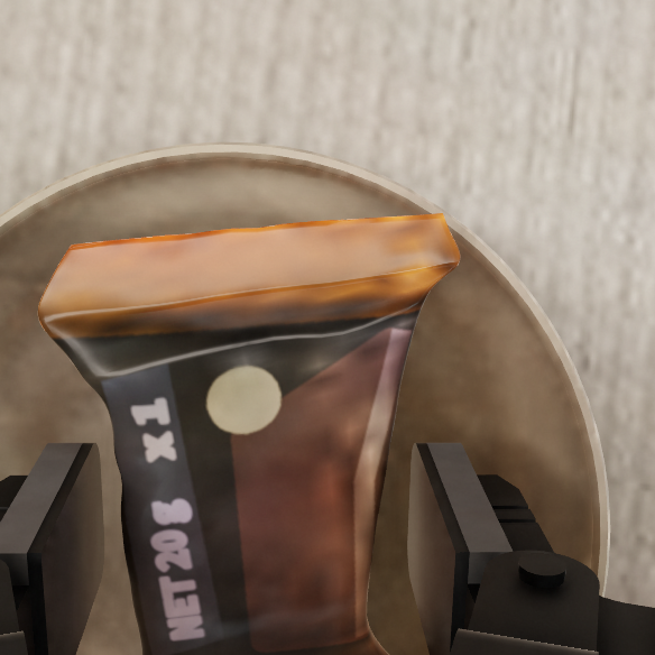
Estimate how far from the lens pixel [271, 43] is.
21 cm
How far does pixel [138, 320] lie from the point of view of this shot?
14 cm
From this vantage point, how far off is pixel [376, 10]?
22 cm
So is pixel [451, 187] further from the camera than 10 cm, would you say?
yes
